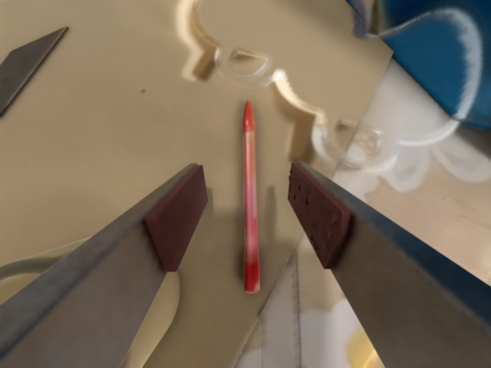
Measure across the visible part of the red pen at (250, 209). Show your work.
Real size ≈ 14.7 cm
Opposite edges: (250, 100), (251, 293)
Size in the image = √((251 - 250)² + (293 - 100)²) = 193 px
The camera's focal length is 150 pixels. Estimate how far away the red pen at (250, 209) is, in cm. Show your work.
Depth = focal length × real size / size in the image = 150 × 14.7 / 193 = 11.4 cm
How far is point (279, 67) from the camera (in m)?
0.131
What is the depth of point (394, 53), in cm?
13.2
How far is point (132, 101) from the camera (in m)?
0.128
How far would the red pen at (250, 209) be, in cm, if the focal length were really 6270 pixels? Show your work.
Depth = focal length × real size / size in the image = 6270 × 14.7 / 193 = 477.6 cm
